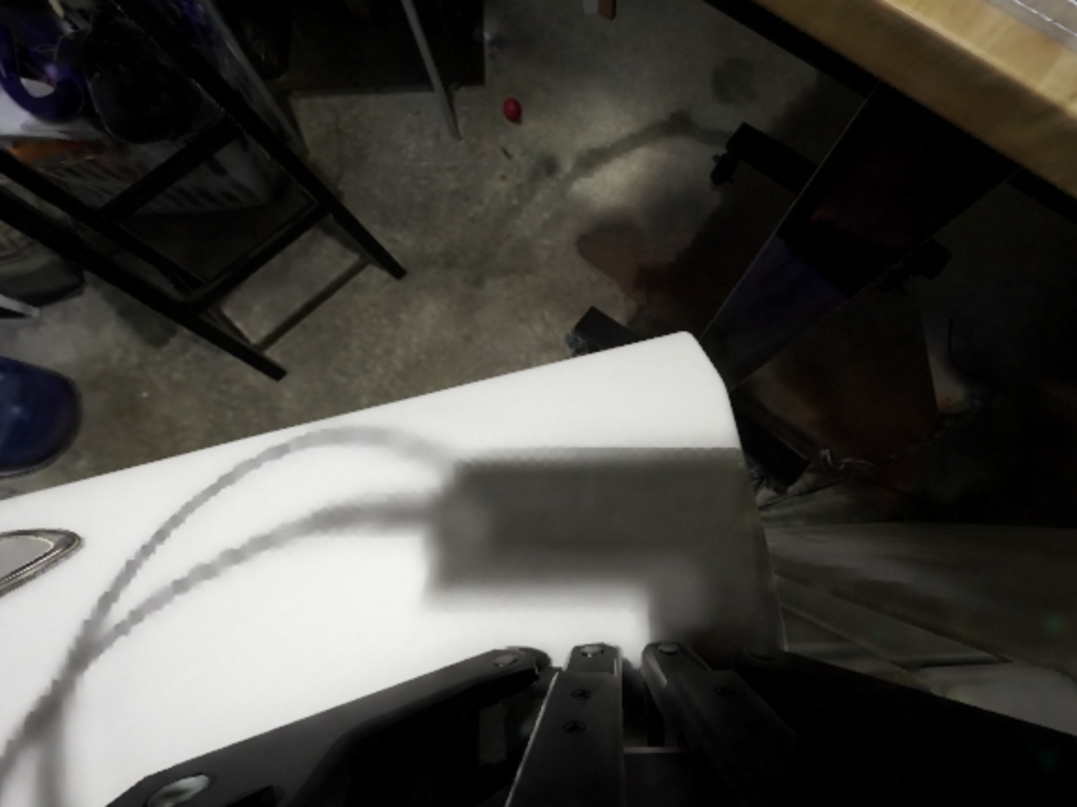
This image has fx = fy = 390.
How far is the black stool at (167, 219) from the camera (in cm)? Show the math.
Physical span ≈ 38.4 cm
Edges: (103, 280), (267, 125)
Span in the image = √((267 - 103)² + (280 - 125)²) = 226 px
Distance = focal length · physical span / span in the image = 390 · 38.4 / 226 = 66.3 cm
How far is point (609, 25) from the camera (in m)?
1.20
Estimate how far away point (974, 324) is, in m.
1.06
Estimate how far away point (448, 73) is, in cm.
116.6
